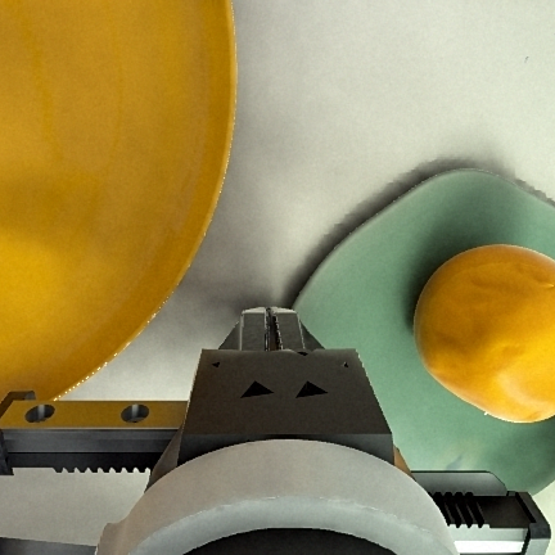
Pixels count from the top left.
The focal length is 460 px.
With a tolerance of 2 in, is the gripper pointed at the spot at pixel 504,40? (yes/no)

no

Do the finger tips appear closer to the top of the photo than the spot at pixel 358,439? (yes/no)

yes

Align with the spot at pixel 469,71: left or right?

right

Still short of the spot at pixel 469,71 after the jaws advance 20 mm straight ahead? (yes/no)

yes

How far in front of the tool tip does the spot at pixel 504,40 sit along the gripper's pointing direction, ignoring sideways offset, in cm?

about 3.6 cm

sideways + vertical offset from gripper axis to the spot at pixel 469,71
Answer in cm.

7.7 cm right, 8.7 cm up

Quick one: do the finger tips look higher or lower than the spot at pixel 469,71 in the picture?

lower

